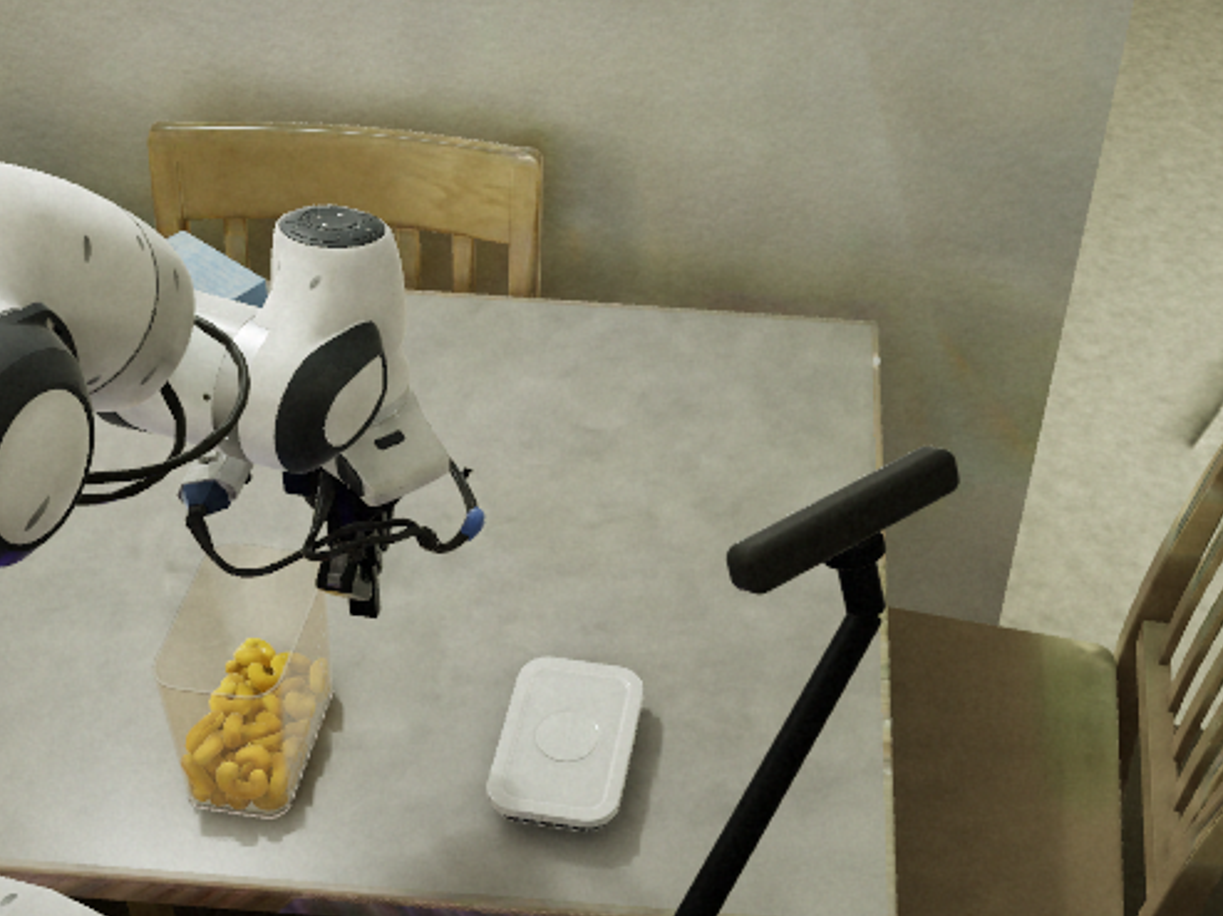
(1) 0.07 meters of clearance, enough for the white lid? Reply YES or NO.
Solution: NO
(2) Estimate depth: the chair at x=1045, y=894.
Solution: 1.8 meters
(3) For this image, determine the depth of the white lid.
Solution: 1.5 meters
